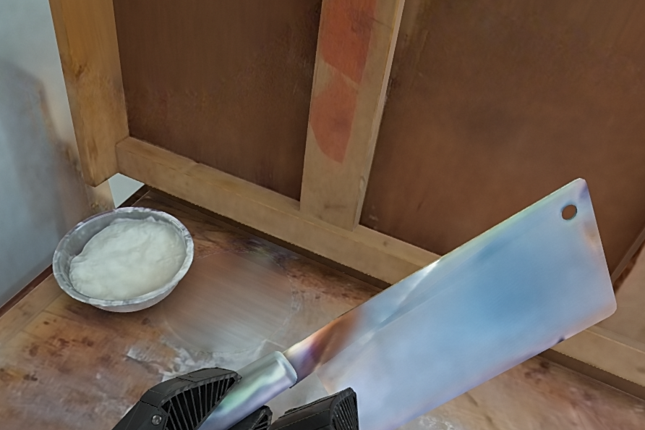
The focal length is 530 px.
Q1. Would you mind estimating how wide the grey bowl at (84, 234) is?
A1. 0.150 metres.

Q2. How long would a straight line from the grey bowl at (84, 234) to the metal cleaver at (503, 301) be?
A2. 0.489 metres.

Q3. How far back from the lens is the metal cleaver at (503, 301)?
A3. 0.299 metres.

